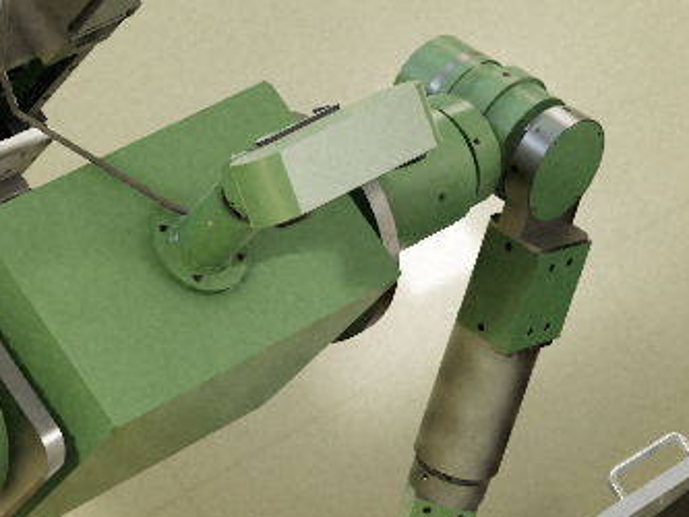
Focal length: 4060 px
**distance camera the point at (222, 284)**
8.6ft

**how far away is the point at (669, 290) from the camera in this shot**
14.1ft

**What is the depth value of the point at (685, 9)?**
14.8ft

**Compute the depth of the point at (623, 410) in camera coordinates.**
13.7ft

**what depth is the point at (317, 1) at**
13.9ft

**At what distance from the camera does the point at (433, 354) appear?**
13.4ft

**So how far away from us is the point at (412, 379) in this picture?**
13.3ft

